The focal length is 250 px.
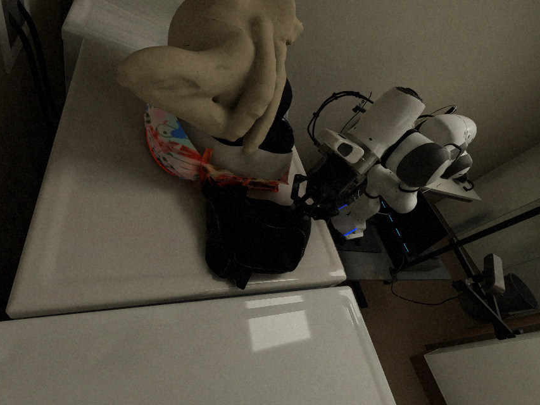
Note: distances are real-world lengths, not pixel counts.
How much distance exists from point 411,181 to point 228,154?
0.379m

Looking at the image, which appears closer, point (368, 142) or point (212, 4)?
point (212, 4)

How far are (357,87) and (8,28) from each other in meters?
2.019

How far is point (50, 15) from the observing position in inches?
42.22

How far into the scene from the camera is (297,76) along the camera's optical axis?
71.92 inches

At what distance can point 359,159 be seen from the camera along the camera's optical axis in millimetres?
496

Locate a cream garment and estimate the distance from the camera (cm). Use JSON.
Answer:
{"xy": [218, 47], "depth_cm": 38.4}

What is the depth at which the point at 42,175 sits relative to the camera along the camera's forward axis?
1.214m

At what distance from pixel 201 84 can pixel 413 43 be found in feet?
6.887

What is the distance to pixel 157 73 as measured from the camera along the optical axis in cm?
31.1

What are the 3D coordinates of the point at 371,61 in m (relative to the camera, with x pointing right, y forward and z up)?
(0.754, 1.865, 1.054)

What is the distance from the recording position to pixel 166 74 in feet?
1.052

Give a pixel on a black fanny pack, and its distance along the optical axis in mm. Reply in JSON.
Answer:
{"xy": [251, 245], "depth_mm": 463}

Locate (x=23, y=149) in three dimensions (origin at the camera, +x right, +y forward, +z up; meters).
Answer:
(-0.875, 0.889, 0.187)

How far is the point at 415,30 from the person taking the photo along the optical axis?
1.748 meters

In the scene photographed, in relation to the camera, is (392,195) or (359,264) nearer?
(392,195)

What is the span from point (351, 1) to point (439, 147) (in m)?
1.498

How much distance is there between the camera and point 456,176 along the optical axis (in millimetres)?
800

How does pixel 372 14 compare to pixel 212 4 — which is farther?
pixel 372 14
